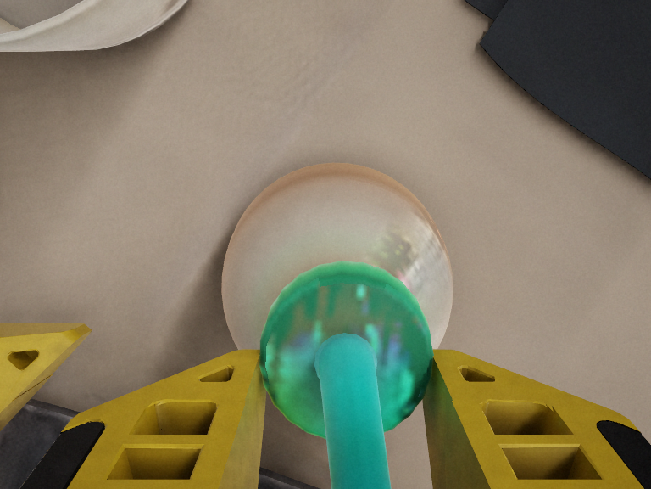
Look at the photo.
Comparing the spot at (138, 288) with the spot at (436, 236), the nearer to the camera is the spot at (436, 236).
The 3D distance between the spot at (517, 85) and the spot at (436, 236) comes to 7.0 cm.
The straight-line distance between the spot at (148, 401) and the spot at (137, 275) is 13.0 cm.
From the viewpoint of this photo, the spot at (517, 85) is 22.8 cm away.
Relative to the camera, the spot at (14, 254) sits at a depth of 23.5 cm.
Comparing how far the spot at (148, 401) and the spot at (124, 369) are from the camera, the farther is the spot at (124, 369).
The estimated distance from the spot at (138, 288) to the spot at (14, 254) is 4.2 cm.
